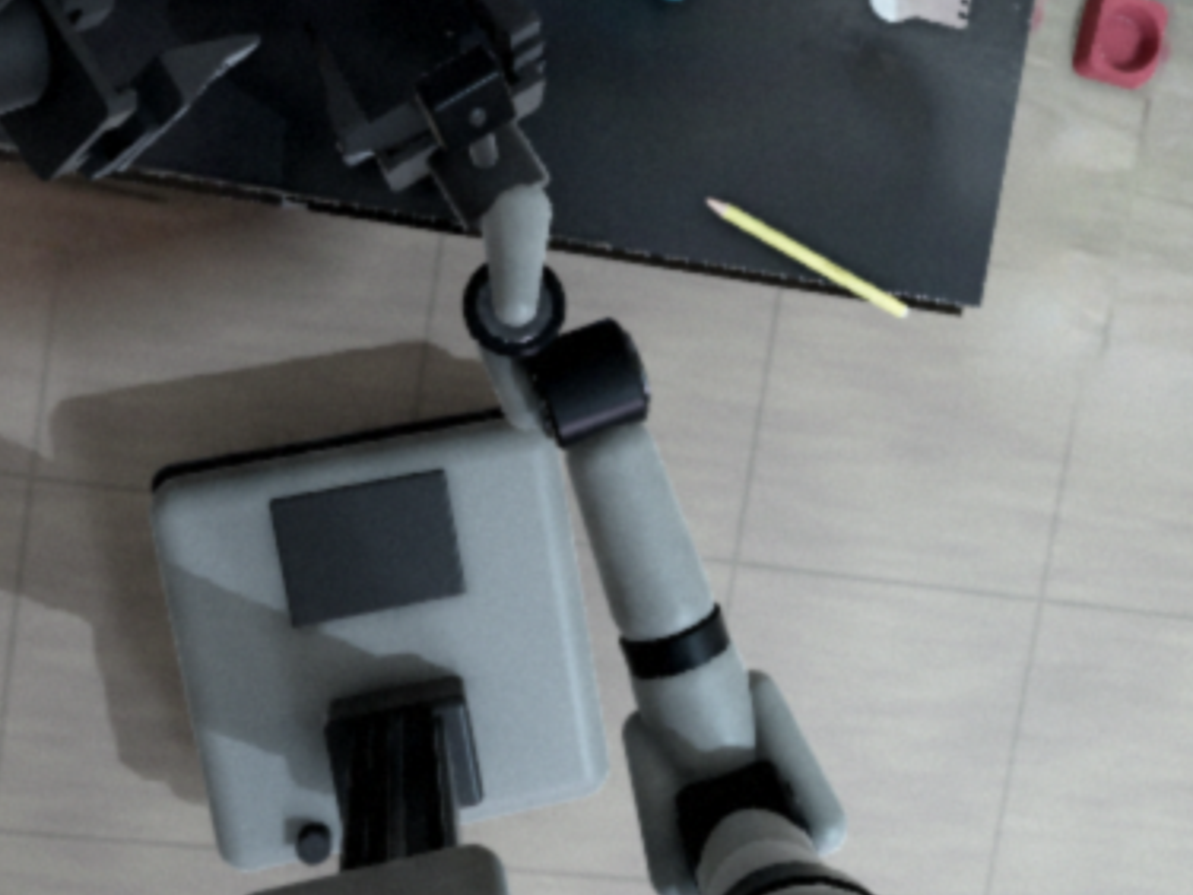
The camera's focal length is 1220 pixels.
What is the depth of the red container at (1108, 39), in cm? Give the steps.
Real span ≈ 11.7 cm
Edges: (1079, 29), (1160, 49)
Span in pixels = √((1160 - 1079)² + (49 - 29)²) = 83 px
Distance from the camera = focal length × real span / span in pixels = 1220 × 11.7 / 83 = 172.0 cm
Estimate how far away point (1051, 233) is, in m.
1.703
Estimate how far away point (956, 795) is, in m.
1.762
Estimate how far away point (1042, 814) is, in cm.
178.6
